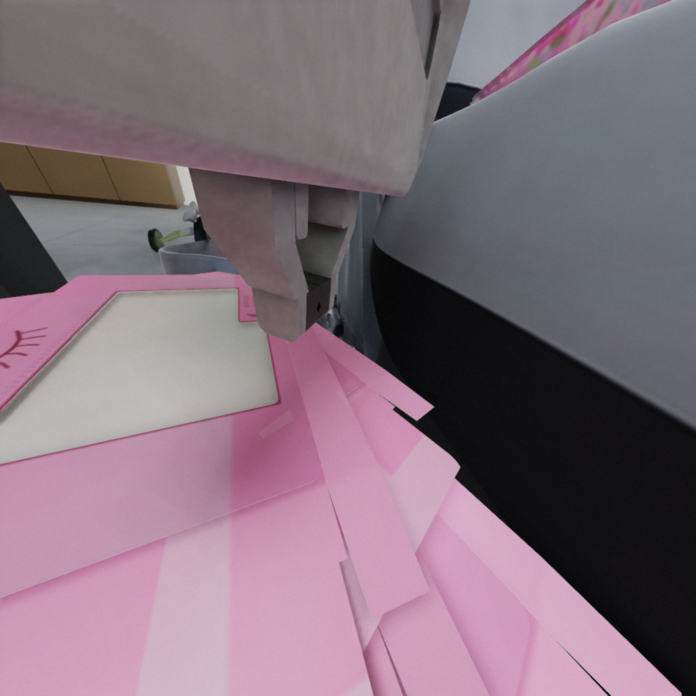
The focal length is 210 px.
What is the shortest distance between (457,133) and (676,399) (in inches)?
7.24

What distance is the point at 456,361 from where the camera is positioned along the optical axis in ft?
0.479

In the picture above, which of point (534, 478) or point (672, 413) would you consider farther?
point (534, 478)

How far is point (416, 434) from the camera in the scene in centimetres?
11.4

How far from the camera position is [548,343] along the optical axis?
0.097m

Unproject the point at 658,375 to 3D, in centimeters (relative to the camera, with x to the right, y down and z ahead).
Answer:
(10.3, 0.9, 7.1)

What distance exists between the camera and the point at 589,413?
88mm

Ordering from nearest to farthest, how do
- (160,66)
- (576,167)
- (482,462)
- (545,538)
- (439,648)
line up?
1. (160,66)
2. (439,648)
3. (576,167)
4. (545,538)
5. (482,462)

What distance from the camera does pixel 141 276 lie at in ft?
0.687

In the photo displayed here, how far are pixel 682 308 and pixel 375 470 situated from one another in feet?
0.379

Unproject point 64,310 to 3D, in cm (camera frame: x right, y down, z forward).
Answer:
(-20.2, -2.7, 15.2)

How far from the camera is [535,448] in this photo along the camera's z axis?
0.108 m

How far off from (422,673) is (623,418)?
0.107 meters

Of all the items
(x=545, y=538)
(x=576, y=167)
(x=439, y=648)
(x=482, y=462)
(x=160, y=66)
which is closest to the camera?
(x=160, y=66)

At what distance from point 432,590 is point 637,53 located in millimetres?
211

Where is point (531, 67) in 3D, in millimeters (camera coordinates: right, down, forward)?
(122, -187, 143)

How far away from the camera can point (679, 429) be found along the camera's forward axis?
0.225ft

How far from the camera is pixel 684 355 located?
0.066 m

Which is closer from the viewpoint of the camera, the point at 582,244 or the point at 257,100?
the point at 257,100

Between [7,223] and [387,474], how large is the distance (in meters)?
0.739

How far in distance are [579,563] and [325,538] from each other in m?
0.122

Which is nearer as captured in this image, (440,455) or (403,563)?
(403,563)

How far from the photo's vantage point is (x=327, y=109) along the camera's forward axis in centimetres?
3.7
